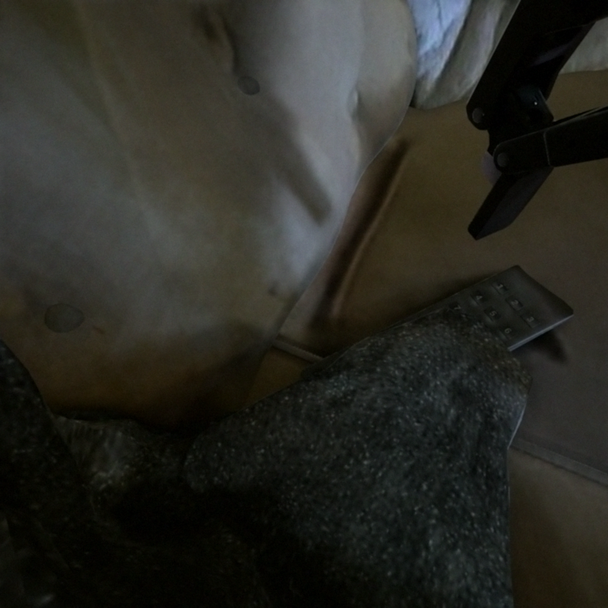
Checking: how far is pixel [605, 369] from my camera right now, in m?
Pixel [605, 369] is at a depth of 0.189 metres.

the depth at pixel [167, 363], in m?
Measured from the camera, pixel [167, 363] is 0.170 metres away.

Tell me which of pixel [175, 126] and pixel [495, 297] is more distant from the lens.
Between pixel [175, 126] and pixel [495, 297], the one lying at greater depth is pixel [495, 297].

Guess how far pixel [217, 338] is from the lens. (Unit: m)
The distance between the lens and pixel [217, 338] is 0.190 metres.

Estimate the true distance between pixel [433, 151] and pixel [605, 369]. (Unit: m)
The Euclidean distance from pixel [433, 151] to pixel [605, 369] measures 0.196 metres.

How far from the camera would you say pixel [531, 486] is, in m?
Judging by eye, pixel [531, 486] is 0.169 metres from the camera.

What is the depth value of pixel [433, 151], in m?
In this image, the depth of pixel [433, 151] is roughly 0.291 metres.

